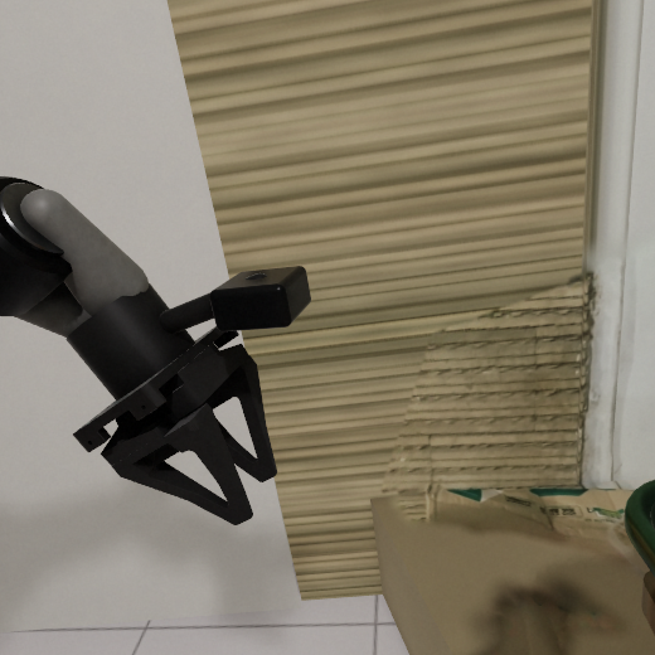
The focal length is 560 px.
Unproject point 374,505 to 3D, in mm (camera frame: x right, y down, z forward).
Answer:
(72, 275, 854)

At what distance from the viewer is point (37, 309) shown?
1.006ft

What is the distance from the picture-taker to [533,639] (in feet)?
1.984

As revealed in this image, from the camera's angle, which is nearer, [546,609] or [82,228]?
[82,228]

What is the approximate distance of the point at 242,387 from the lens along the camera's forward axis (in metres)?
0.350

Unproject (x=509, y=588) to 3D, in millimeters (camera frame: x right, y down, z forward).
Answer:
(221, 318, 672)

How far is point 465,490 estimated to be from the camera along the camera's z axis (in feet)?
2.811

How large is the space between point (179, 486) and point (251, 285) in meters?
0.129

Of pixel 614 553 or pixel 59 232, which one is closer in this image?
pixel 59 232

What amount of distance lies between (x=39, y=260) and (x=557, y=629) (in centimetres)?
63.8

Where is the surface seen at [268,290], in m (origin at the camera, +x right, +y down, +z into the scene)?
(-0.029, -0.018, 0.274)

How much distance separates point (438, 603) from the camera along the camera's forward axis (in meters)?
0.666

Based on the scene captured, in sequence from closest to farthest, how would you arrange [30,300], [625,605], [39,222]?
[39,222] → [30,300] → [625,605]

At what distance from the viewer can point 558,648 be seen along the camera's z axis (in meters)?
0.591

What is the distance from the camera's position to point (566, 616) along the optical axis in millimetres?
625

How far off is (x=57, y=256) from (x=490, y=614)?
24.04 inches

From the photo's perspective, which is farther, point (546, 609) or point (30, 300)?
point (546, 609)

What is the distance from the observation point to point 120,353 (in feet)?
0.996

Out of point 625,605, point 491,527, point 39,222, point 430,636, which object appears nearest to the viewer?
point 39,222

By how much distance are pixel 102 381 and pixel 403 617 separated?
685mm

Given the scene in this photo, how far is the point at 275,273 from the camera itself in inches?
11.67

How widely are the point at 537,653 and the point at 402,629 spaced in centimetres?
30.2

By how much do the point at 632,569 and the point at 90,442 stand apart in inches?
26.19
